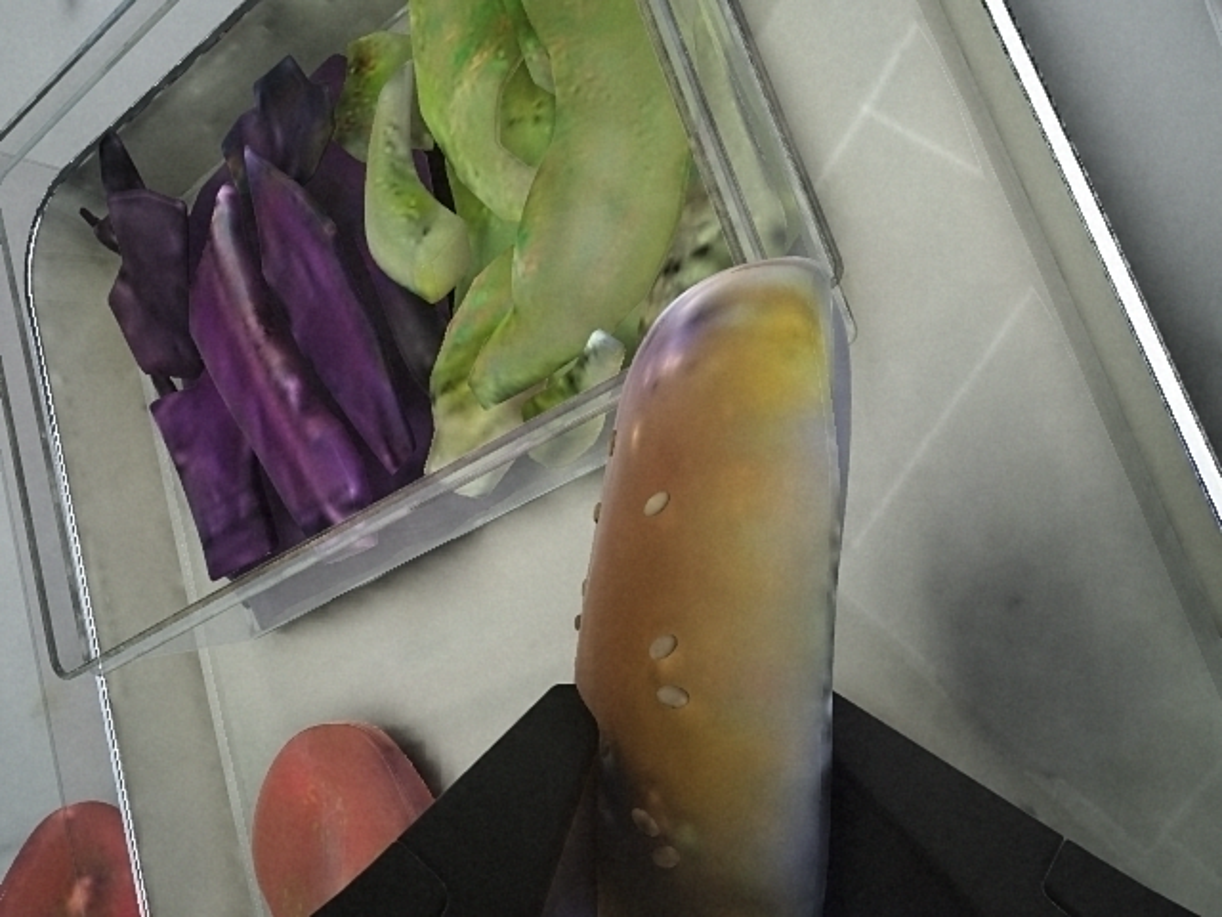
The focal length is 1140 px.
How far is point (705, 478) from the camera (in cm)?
8.8
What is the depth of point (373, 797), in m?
0.250
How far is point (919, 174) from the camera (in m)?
0.202
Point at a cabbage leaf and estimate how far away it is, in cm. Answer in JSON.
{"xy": [189, 436], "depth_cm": 27.7}
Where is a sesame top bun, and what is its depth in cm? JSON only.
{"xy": [695, 761], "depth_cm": 8.4}
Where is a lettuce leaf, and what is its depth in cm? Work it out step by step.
Location: (407, 251)
Endpoints: (376, 106), (438, 301)
Apparent size = sqrt((438 - 376)**2 + (301 - 106)**2) = 205 px
True size ~ 4.6 cm
Depth = focal length * true size / apparent size = 1140 * 4.6 / 205 = 25.6 cm
